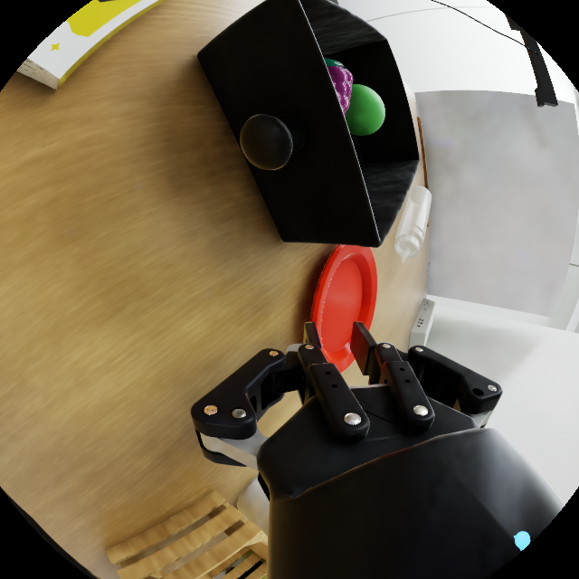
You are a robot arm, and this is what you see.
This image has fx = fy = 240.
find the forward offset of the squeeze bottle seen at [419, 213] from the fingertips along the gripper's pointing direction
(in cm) about 20.7 cm
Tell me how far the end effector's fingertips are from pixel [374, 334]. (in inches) about 7.9 in
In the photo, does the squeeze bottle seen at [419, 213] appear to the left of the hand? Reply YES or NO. NO
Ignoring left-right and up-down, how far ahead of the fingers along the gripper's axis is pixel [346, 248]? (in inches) about 1.7 in
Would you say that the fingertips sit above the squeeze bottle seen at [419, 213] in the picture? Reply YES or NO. NO
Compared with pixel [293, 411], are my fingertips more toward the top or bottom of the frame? top
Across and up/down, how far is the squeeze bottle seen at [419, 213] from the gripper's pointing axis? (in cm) 18.3 cm to the right and 10.9 cm up
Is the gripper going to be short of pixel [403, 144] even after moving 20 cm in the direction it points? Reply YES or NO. NO
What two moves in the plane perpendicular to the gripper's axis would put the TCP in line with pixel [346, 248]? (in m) 0.017 m to the right and 0.058 m up
